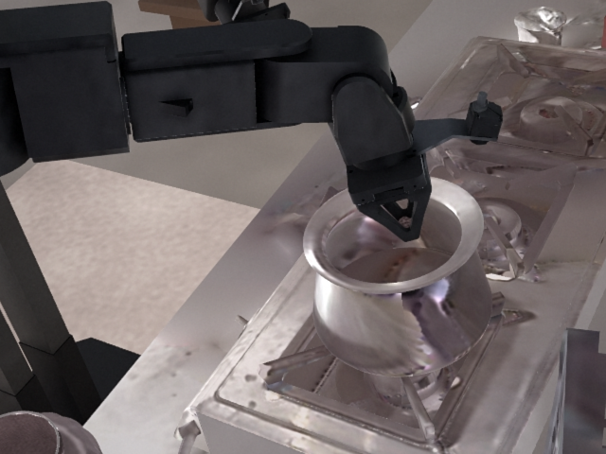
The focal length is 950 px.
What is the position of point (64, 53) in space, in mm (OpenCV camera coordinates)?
(-174, -127, 689)

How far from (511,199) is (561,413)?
1.254 feet

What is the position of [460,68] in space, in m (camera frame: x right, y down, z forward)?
(0.225, -0.226, 1.356)

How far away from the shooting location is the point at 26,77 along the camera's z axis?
694 mm

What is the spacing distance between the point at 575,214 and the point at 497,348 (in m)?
0.23

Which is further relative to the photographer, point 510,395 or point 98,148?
point 510,395

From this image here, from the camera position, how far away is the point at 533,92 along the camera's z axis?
4.500 ft

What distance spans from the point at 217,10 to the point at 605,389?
672 millimetres

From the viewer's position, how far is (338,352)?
90.6 cm

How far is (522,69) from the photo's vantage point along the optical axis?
4.215ft

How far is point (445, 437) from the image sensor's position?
87.9 centimetres

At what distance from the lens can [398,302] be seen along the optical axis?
848mm

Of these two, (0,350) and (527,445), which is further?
(0,350)

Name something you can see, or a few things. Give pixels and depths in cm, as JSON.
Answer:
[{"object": "grey plastic crate", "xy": [577, 434], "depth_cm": 93.2}, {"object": "gas hose", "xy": [186, 431], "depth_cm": 94.9}]

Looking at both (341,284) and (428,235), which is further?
(428,235)

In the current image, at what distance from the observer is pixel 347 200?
93.8 centimetres

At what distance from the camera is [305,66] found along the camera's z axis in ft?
2.42

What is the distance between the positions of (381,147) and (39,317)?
2.982ft
